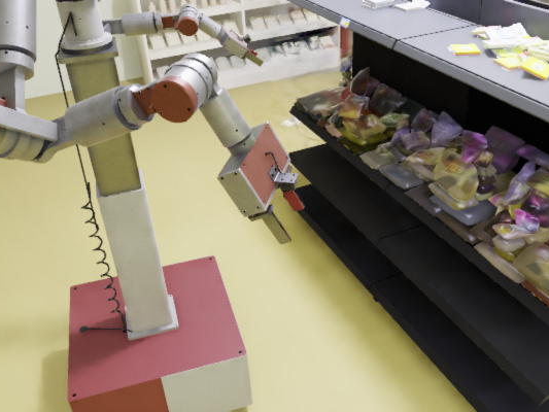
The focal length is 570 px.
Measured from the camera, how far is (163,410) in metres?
1.918

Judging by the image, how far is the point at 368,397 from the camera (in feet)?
6.872

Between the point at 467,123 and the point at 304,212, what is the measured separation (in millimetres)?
1017

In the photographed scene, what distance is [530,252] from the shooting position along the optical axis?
5.400 feet

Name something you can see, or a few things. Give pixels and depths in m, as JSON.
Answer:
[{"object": "white note packet", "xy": [498, 33], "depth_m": 1.805}, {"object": "yellow note packet", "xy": [455, 47], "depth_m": 1.774}, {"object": "snack packet", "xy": [362, 77], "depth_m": 2.469}]

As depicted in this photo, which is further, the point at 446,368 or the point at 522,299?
the point at 446,368

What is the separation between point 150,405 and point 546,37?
173.5cm

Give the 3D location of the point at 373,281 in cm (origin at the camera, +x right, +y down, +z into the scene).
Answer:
(43.1, 33.0, 246.7)

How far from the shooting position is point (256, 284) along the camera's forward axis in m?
2.663

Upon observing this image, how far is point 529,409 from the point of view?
6.169ft

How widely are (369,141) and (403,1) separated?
59.2 cm

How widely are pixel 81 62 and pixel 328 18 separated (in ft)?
3.704

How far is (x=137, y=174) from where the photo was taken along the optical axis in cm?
170.4

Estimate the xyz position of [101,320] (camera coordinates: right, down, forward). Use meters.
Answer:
(-0.627, 0.417, 2.075)

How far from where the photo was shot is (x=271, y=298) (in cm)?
257.9

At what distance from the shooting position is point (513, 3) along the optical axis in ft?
6.043

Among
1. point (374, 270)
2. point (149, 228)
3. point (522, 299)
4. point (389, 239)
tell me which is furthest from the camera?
point (374, 270)
